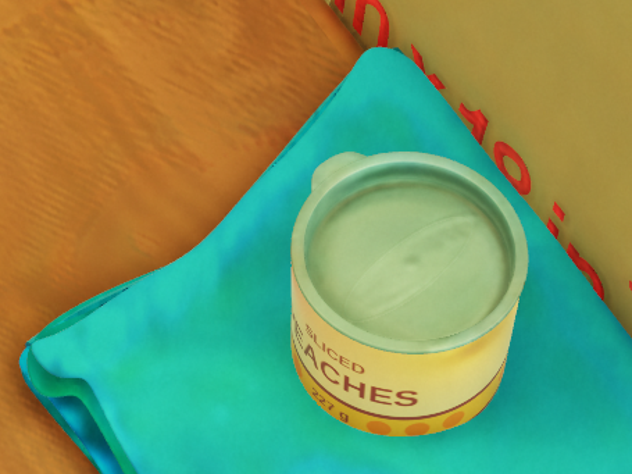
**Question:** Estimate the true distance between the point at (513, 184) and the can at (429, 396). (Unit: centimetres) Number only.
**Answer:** 9.9

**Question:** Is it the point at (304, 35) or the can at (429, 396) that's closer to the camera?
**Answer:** can at (429, 396)

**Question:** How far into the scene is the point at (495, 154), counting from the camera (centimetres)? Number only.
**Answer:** 73.7

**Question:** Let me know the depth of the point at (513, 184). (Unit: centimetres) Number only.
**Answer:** 73.4

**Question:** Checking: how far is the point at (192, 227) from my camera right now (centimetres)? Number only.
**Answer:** 73.7

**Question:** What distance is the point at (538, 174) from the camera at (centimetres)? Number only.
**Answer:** 71.8

